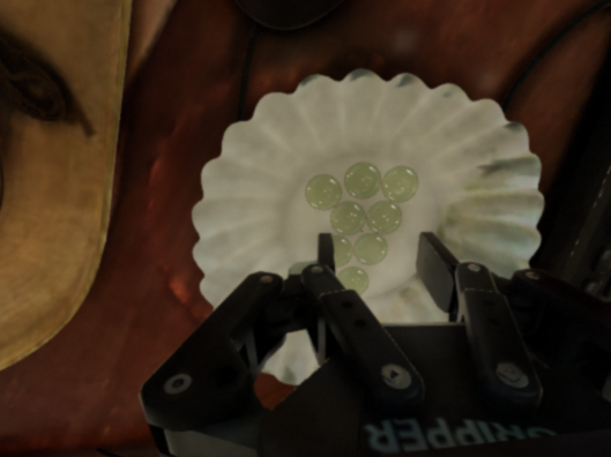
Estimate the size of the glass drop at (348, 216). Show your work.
Real size ≈ 1.9 cm
Edges: (335, 230), (360, 206)
Size in the image = sqrt((360 - 335)^2 + (230 - 206)^2) = 35 px
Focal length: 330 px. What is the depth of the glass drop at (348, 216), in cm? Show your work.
Depth = focal length * real size / size in the image = 330 * 1.9 / 35 = 17.9 cm
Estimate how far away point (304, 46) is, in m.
0.154
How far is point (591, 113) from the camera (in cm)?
16.8
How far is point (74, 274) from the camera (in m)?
0.174
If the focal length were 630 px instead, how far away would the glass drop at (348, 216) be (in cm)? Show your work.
Depth = focal length * real size / size in the image = 630 * 1.9 / 35 = 34.2 cm
